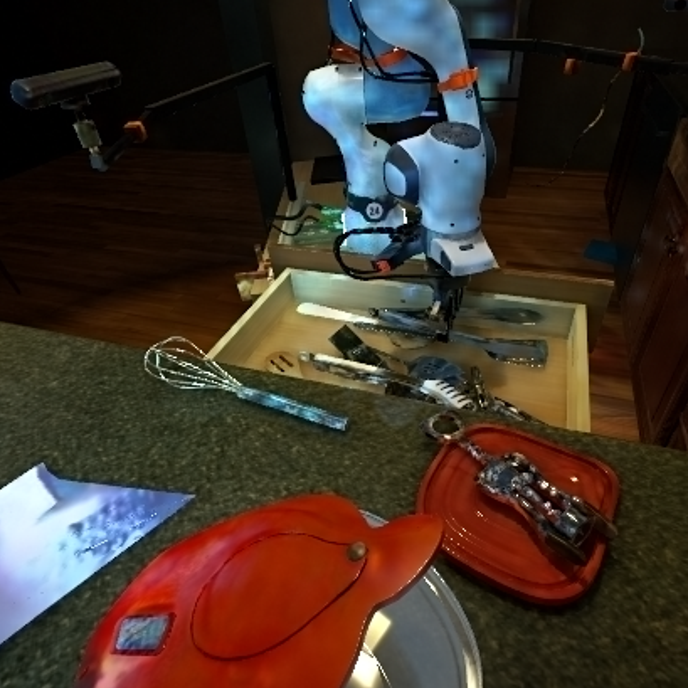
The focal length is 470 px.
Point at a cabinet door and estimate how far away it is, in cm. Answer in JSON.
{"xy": [670, 226], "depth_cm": 152.2}
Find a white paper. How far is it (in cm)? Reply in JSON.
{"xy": [2, 594], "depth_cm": 38.7}
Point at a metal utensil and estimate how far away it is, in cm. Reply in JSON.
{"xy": [443, 372], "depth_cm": 78.5}
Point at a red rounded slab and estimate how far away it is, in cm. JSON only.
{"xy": [278, 641], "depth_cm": 25.0}
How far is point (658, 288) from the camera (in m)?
1.522
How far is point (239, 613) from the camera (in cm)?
27.2
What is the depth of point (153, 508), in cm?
44.3
